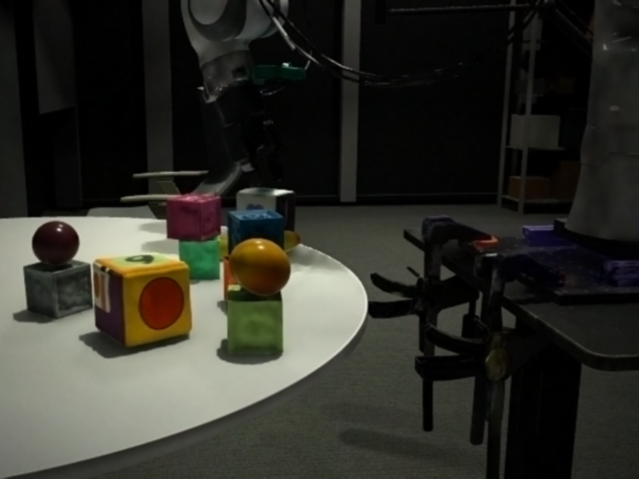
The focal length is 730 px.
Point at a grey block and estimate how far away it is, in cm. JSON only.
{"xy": [74, 276], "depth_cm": 83.0}
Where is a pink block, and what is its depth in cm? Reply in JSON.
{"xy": [192, 218], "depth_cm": 95.6}
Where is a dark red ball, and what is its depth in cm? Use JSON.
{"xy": [57, 243], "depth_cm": 80.8}
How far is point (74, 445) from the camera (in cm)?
53.6
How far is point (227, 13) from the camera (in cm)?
105.2
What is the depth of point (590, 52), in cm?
126.1
